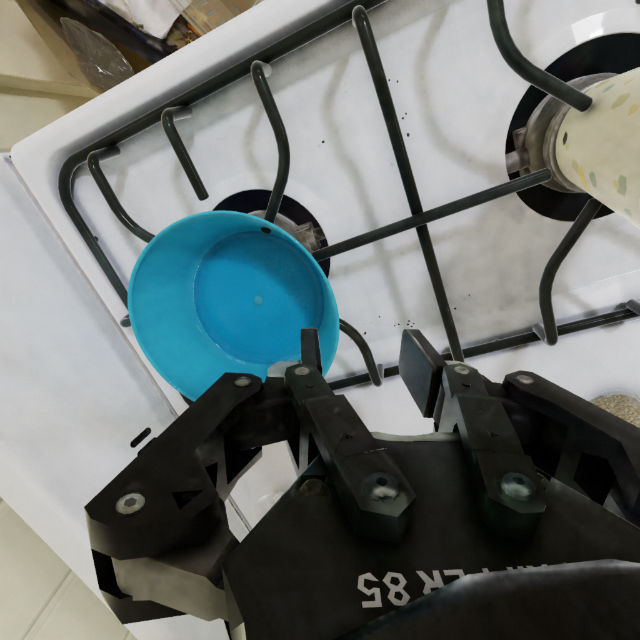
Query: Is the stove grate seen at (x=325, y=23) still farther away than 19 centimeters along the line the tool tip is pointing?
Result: no
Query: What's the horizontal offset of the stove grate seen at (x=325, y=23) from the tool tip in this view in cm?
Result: left by 0.7 centimeters
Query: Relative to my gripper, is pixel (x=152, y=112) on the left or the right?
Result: left
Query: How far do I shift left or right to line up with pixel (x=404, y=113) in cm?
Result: right by 4.6 centimeters
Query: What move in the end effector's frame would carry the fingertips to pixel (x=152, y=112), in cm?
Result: left by 11.3 centimeters, then up by 10.7 centimeters, then forward by 12.4 centimeters
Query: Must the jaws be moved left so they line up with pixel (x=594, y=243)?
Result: no
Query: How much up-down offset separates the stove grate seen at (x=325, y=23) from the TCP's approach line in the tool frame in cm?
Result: up by 14.7 centimeters
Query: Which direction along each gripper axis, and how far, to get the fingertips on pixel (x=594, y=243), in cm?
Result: right by 17.8 centimeters, then up by 2.7 centimeters, then forward by 9.4 centimeters
